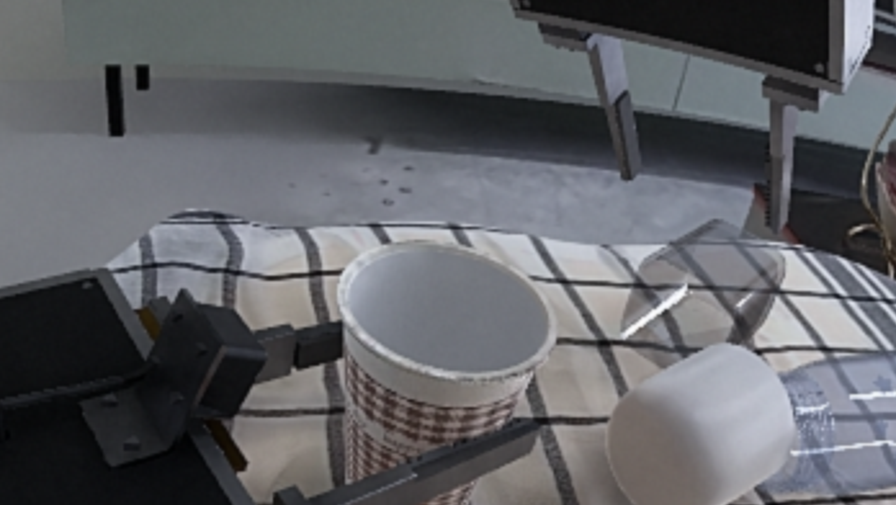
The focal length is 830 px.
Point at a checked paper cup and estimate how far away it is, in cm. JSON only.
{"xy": [438, 315], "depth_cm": 31.1}
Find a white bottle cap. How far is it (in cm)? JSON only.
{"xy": [709, 416], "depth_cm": 31.9}
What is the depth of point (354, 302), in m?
0.282
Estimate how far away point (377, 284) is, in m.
0.292
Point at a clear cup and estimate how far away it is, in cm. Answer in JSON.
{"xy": [724, 279], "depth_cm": 40.2}
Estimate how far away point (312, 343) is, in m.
0.292
